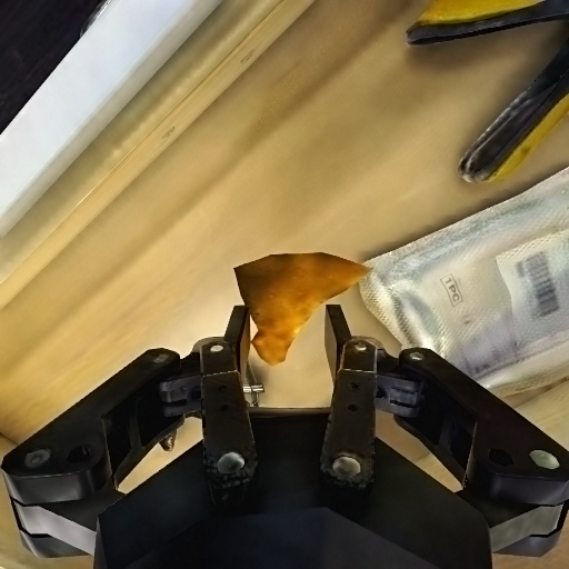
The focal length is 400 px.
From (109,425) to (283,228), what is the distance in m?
0.175

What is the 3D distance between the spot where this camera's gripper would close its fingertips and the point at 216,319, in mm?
115

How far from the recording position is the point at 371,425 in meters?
0.097

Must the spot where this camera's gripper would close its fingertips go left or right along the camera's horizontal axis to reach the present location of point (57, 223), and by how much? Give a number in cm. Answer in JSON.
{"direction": "left", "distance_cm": 10.2}

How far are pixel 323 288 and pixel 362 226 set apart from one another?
11.1cm

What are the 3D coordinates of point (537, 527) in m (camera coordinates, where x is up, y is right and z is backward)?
(-0.057, 0.060, -0.093)

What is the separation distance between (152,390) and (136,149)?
0.321 feet

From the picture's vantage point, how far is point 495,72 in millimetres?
222

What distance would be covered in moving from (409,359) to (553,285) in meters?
0.195

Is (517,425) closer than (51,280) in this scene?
Yes

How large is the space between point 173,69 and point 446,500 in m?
0.163

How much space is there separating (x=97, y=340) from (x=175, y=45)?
0.225 metres

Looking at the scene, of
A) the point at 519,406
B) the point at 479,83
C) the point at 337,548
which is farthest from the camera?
the point at 519,406

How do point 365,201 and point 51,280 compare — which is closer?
point 365,201

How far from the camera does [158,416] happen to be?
0.140m

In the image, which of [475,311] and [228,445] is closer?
[228,445]

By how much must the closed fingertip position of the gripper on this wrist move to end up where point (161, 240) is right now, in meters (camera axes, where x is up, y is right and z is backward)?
(0.047, -0.083, -0.077)

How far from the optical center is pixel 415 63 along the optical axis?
0.220 m

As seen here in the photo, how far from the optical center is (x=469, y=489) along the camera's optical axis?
9.5 cm

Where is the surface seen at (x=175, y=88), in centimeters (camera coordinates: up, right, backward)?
(7.6, -4.2, -15.3)

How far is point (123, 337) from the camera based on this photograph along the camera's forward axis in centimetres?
29.5

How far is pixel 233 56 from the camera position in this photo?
0.159m

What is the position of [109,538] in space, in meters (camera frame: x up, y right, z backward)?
(-0.050, -0.034, -0.078)

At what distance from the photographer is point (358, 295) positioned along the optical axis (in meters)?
0.281

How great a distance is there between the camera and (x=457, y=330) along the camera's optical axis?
0.906ft

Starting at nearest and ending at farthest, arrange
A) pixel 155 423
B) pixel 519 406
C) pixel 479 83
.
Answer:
1. pixel 155 423
2. pixel 479 83
3. pixel 519 406

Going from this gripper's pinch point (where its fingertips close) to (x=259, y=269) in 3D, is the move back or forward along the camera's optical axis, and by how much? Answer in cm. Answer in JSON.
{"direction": "back", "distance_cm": 3.1}
